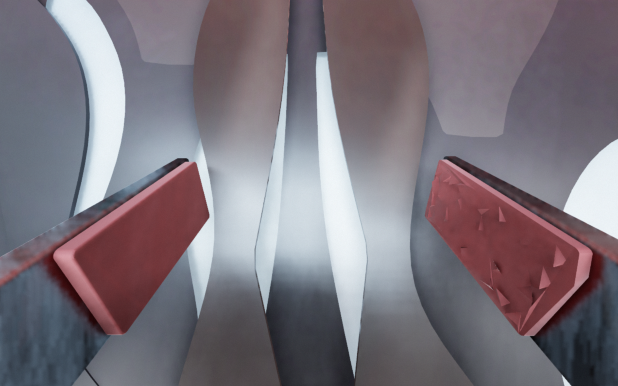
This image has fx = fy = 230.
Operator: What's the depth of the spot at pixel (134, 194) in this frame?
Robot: 5 centimeters.
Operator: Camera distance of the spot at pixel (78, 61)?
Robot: 10 centimeters.
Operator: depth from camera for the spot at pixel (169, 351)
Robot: 9 centimeters.
